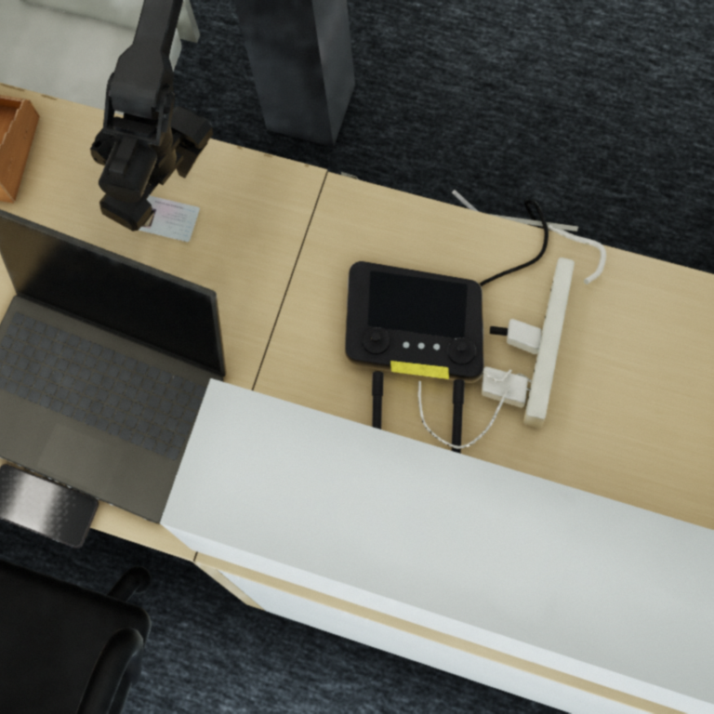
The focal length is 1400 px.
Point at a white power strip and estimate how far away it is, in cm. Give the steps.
Position in the image: (540, 385)
Opposite edges: (507, 334), (558, 344)
Size in the image = sqrt((558 - 507)**2 + (344 - 334)**2) = 52 px
Actual size ~ 6.7 cm
Distance from the camera = focal length * actual size / size in the image = 1400 * 6.7 / 52 = 180.4 cm
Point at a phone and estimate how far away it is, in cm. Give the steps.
Position in the image: (72, 511)
Opposite edges: (31, 530), (50, 480)
Size in the image = sqrt((50 - 31)**2 + (530 - 480)**2) = 53 px
Actual size ~ 7.2 cm
Distance from the camera = focal length * actual size / size in the image = 1400 * 7.2 / 53 = 190.2 cm
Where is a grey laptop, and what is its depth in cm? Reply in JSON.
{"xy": [109, 390], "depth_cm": 191.4}
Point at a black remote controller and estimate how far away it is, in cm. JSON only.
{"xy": [414, 325], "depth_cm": 185.9}
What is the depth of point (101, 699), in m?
1.87
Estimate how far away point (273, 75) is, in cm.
252.8
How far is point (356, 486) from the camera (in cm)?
161.7
